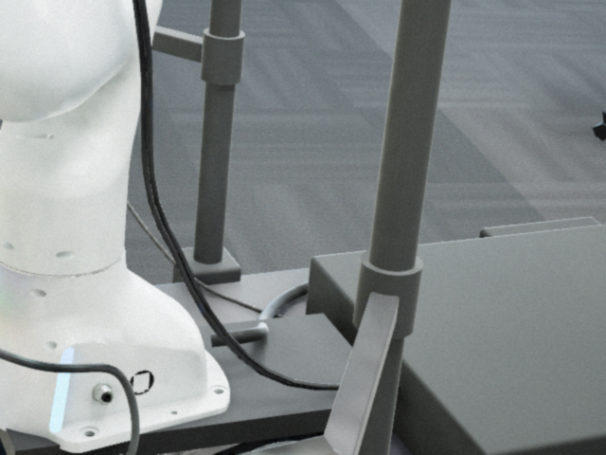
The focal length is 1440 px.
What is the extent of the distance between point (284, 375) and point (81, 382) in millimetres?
180

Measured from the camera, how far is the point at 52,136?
1.138m

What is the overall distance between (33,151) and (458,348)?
445mm

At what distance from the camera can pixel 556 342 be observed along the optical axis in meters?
1.362

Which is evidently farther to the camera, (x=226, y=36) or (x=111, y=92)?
(x=226, y=36)

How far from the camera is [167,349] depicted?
1212 millimetres

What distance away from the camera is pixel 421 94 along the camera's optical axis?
3.070 feet

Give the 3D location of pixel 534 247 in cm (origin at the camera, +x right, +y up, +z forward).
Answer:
(24.9, -2.2, 154.9)

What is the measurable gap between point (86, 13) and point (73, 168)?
146 mm

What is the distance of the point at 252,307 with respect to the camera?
5.099ft

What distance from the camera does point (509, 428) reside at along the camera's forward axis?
47.96 inches

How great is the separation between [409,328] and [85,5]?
1.062 feet

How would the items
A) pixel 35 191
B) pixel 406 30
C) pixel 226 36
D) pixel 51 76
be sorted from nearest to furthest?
pixel 406 30 → pixel 51 76 → pixel 35 191 → pixel 226 36

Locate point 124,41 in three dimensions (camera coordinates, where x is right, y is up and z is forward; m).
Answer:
(-0.135, 0.141, 1.092)

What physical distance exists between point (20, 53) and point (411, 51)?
27.4cm

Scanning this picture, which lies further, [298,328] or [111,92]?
[298,328]

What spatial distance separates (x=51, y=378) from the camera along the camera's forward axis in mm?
1166

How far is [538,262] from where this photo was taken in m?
1.518

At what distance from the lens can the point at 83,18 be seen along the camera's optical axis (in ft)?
3.356

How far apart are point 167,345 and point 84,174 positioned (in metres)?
0.174

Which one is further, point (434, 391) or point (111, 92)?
point (434, 391)

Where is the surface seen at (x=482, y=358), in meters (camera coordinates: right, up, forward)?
(0.164, -0.120, 1.322)

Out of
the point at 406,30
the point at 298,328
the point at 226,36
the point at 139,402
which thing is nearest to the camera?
the point at 406,30
